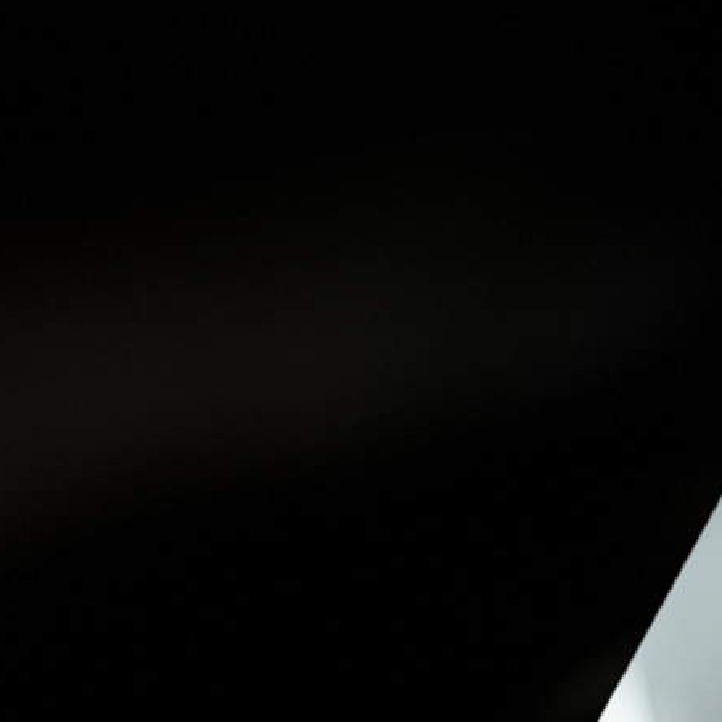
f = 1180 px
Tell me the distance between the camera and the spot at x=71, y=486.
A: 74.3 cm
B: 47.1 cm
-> B
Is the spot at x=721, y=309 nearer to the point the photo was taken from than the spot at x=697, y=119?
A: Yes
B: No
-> B
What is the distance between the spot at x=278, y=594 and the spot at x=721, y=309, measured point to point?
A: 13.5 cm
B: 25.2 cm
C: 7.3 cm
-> B
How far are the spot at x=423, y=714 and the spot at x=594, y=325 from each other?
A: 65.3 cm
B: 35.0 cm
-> B
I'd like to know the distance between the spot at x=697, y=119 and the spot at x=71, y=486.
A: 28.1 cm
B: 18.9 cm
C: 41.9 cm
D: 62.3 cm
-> A
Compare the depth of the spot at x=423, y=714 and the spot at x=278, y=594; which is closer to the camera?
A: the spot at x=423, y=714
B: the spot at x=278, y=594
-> B
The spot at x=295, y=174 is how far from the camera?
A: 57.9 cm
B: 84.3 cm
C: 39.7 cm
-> C
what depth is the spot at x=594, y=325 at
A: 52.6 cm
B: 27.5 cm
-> A
